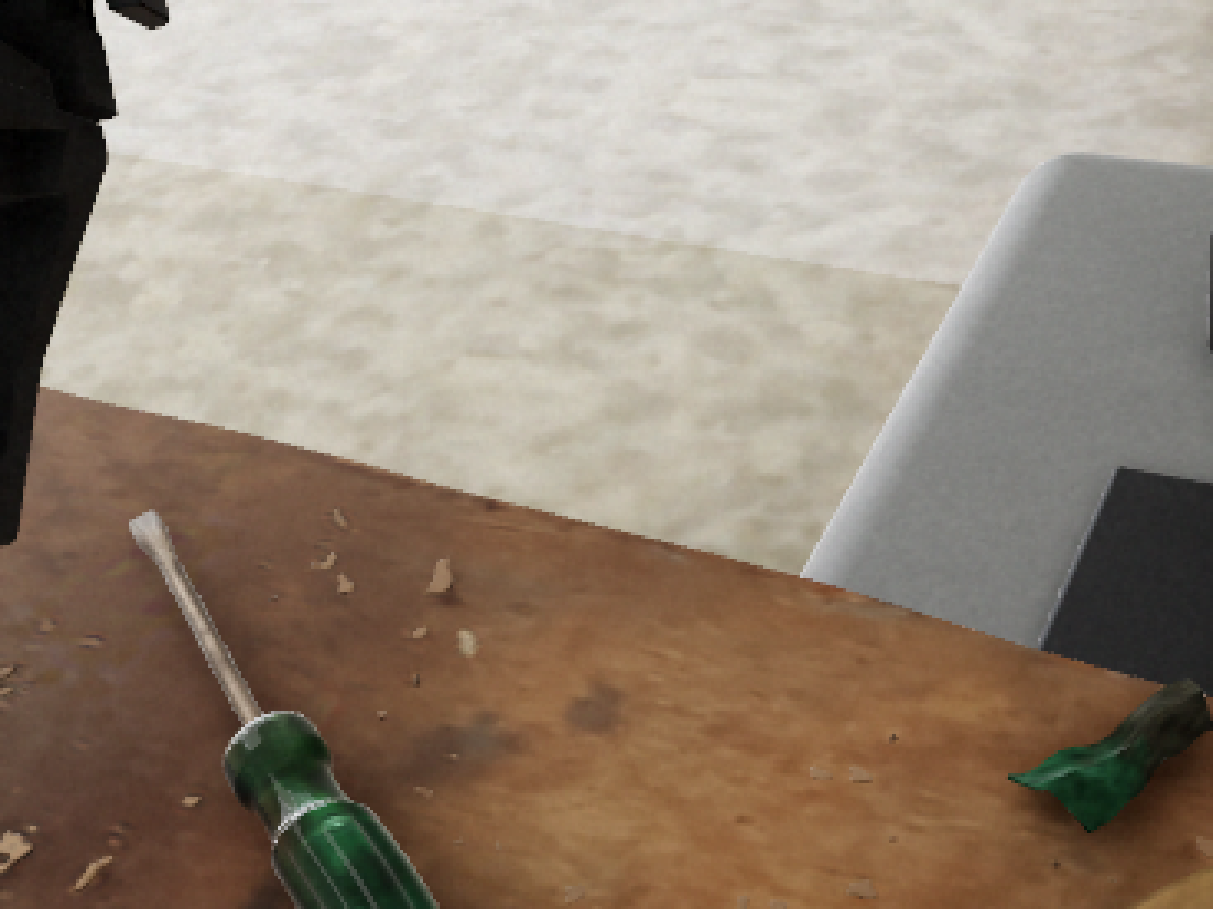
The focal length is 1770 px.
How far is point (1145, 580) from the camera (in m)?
0.804
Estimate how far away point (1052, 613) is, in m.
0.800
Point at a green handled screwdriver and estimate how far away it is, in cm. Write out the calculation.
Position in the image: (302, 821)
Endpoints: (224, 778), (313, 725)
Span in pixels = √((313 − 224)² + (778 − 725)²) = 104 px
Actual span ≈ 2.3 cm
Distance = focal length × actual span / span in pixels = 1770 × 2.3 / 104 = 39.1 cm
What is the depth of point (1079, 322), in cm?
95.2
